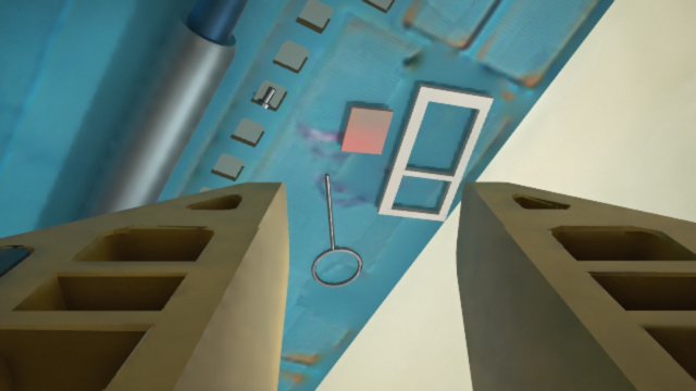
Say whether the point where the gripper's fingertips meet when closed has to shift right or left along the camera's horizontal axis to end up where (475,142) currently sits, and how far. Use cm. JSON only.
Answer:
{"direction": "right", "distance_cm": 2.2}

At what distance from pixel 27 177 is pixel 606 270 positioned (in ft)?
0.366

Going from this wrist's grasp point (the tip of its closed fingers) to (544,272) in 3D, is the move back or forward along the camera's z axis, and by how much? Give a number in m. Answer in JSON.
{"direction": "back", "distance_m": 0.037}

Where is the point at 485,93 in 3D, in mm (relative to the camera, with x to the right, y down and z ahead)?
(27, -20, 148)

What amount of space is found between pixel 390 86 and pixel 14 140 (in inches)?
2.69

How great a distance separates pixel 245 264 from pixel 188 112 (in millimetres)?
64

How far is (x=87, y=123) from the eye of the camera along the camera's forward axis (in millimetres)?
137

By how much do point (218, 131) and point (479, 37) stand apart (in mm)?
51

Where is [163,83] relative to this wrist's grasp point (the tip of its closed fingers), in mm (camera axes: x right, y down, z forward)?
(-33, -21, 22)

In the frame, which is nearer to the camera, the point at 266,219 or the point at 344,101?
the point at 266,219

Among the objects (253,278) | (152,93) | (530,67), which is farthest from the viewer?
(530,67)

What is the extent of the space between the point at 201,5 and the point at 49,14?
0.026 metres

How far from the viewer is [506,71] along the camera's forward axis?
0.146 m

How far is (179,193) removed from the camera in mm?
149

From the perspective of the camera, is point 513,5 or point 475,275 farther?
point 513,5

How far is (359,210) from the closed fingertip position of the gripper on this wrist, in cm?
5.9

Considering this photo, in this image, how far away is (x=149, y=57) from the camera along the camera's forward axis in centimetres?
13.2

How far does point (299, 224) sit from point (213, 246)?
0.088m

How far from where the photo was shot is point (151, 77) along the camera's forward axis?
12.4 centimetres

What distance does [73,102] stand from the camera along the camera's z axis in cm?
13.4

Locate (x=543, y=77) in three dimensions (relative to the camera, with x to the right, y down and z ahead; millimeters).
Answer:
(38, -23, 149)

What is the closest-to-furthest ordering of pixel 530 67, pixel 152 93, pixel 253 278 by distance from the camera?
1. pixel 253 278
2. pixel 152 93
3. pixel 530 67

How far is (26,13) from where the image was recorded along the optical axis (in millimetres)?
124

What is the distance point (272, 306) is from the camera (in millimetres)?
89

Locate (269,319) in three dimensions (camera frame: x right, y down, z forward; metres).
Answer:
(-0.009, 0.014, 0.087)

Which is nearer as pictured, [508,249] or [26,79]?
[508,249]

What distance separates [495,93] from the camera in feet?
0.488
